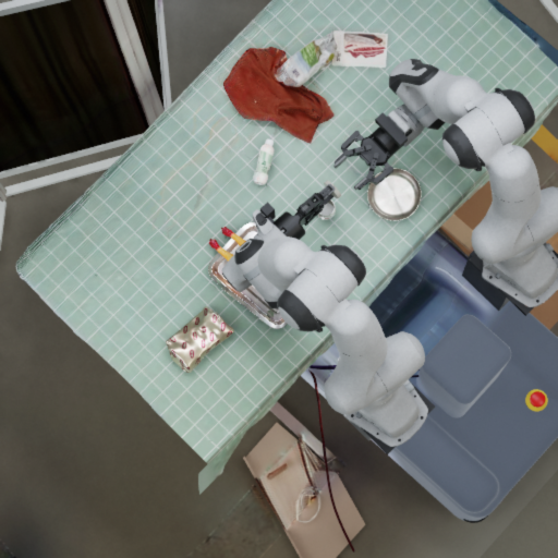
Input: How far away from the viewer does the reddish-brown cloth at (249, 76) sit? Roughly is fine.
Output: 15 feet
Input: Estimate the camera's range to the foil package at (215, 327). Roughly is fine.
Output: 15 feet
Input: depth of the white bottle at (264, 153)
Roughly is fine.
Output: 15 feet
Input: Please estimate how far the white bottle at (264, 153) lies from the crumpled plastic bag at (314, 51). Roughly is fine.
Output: 1 foot
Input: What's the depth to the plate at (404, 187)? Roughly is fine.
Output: 15 feet
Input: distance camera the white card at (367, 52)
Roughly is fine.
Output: 15 feet
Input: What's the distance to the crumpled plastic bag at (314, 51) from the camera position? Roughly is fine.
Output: 15 feet
